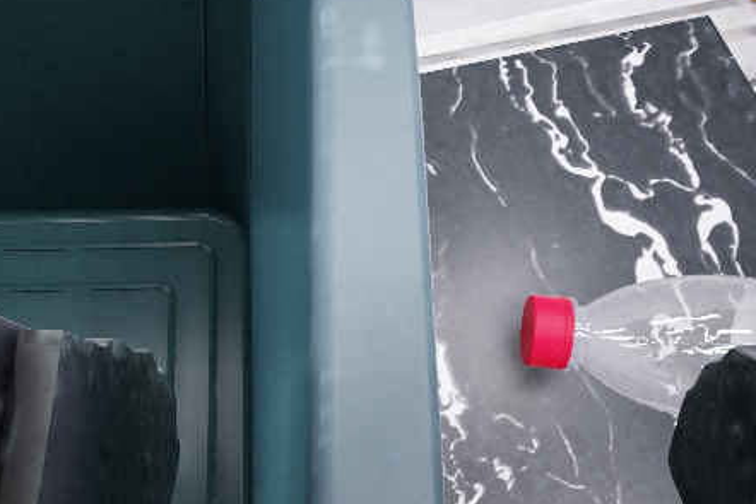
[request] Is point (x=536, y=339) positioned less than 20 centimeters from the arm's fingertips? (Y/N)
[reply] N
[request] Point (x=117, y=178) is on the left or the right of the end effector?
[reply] left
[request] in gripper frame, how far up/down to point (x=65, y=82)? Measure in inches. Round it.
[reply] down: 4 inches
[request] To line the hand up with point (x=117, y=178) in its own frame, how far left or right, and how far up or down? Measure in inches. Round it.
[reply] left: 4 inches / down: 6 inches
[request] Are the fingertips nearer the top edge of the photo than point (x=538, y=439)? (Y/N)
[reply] Y
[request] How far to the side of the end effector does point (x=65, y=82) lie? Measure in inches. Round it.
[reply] left: 4 inches
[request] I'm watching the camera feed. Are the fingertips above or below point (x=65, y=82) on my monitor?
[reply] below
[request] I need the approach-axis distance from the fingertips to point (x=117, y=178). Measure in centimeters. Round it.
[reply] 33 centimeters
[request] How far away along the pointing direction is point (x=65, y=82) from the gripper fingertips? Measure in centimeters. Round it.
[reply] 30 centimeters
